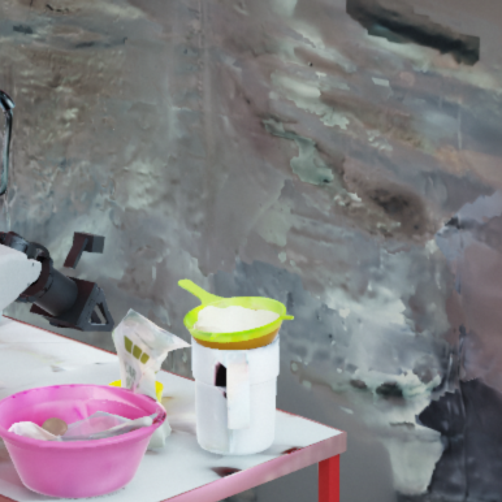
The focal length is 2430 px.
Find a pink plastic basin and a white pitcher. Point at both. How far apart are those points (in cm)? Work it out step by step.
Pink plastic basin: pixel (117, 458), depth ≈ 324.6 cm
White pitcher: pixel (243, 422), depth ≈ 335.0 cm
Difference in the image plane ≈ 18.0 cm
Depth difference = 335.0 − 324.6 = 10.4 cm
Straight-line distance = √(difference in the image plane² + depth difference²) = √(18.0² + 10.4²) = 20.8 cm
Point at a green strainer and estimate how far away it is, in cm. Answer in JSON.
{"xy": [229, 329], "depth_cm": 345.3}
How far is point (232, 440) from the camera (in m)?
3.400
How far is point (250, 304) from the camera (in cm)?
345.7
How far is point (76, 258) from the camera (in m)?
3.449
